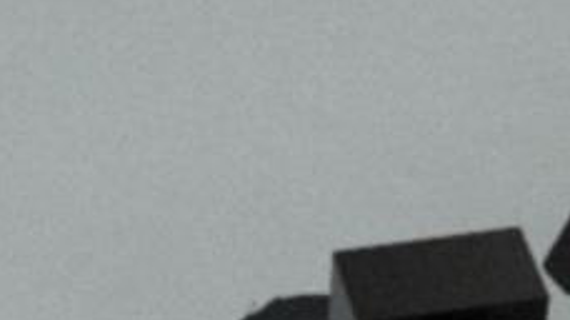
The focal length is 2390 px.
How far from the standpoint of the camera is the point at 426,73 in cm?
99.4

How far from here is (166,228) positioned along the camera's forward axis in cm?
90.0

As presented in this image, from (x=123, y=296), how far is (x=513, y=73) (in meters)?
0.218

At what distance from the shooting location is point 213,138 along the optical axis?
0.954 m

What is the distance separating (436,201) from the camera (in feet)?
2.993

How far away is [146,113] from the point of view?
38.26 inches

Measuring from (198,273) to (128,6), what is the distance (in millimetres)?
210

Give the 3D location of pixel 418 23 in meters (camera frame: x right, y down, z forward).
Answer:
(0.058, -0.059, 1.031)

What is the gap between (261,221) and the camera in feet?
2.963

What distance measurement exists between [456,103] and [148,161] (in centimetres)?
13.0

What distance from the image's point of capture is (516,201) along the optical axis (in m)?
0.911

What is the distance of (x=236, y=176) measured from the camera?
93.0 centimetres

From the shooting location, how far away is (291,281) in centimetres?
86.9

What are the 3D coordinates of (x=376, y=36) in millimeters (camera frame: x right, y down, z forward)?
(39, -53, 1022)

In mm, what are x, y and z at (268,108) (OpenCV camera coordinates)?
(-7, -21, 973)

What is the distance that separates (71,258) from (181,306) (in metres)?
0.052
